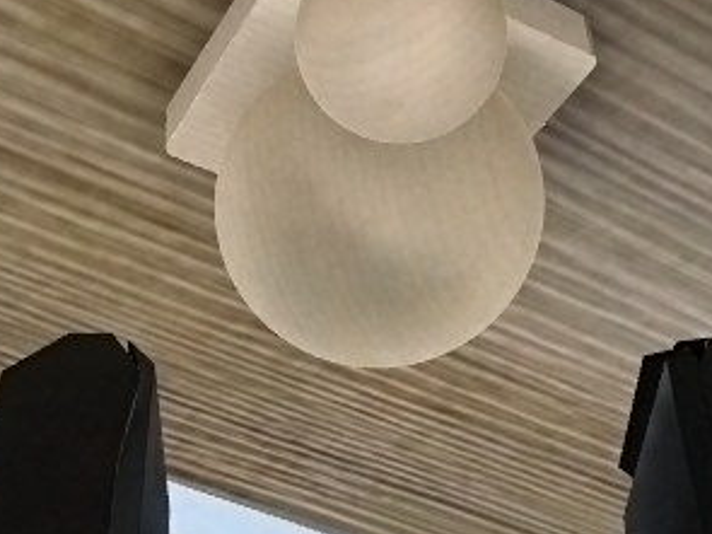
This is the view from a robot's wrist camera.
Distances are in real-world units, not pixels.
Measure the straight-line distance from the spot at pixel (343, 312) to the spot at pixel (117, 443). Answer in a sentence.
The Euclidean distance from the spot at pixel (343, 312) to the spot at pixel (117, 443) measures 51 mm.
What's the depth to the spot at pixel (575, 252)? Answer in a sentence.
In camera coordinates, the spot at pixel (575, 252) has a depth of 228 mm.
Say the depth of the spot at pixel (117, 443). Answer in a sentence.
Looking through the camera, the spot at pixel (117, 443) is about 118 mm away.
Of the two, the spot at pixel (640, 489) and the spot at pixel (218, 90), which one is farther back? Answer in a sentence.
Of the spot at pixel (640, 489) and the spot at pixel (218, 90), the one farther from the camera is the spot at pixel (218, 90).
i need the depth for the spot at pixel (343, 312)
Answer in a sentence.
Seen from the camera, the spot at pixel (343, 312) lies at a depth of 164 mm.
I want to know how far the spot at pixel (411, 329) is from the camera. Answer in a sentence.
The spot at pixel (411, 329) appears at a camera distance of 166 mm.
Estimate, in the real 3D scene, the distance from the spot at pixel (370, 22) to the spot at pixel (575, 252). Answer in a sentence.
In the real scene, the spot at pixel (370, 22) and the spot at pixel (575, 252) are separated by 112 mm, point to point.
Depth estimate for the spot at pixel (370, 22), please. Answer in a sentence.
The spot at pixel (370, 22) is at a depth of 123 mm.
